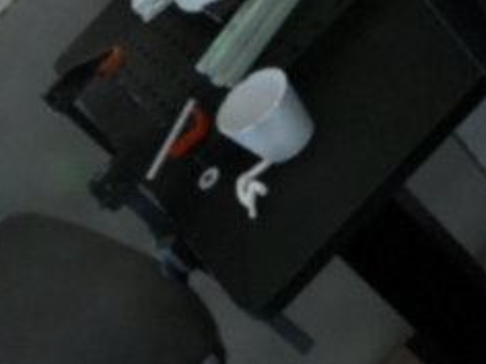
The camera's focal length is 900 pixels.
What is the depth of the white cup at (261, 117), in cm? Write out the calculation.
Real size ≈ 6.7 cm
Edges: (239, 82), (288, 159)
Size in pixels = √((288 − 239)² + (159 − 82)²) = 91 px
Depth = focal length × real size / size in pixels = 900 × 6.7 / 91 = 66.3 cm
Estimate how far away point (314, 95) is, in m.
0.661
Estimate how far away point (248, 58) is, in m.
0.726
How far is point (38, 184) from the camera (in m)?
1.251
